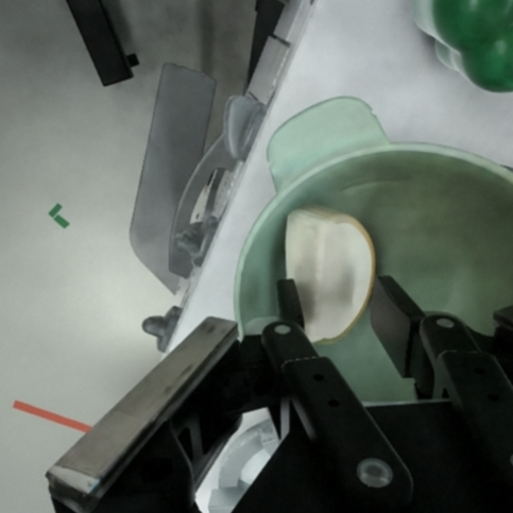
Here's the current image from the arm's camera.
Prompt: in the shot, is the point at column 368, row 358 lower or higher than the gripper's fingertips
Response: In the shot, the point at column 368, row 358 appears lower than the gripper's fingertips.

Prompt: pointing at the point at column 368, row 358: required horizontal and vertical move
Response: That's 2.4 cm to the right and 4.2 cm down.

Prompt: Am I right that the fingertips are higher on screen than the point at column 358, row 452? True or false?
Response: True.

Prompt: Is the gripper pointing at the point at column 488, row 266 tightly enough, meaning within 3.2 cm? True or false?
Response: False

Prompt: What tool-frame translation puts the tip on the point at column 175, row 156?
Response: The point at column 175, row 156 is 10.2 cm to the left, 1.6 cm up and 30.1 cm forward.

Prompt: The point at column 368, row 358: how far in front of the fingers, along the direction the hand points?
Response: 2.3 cm forward.

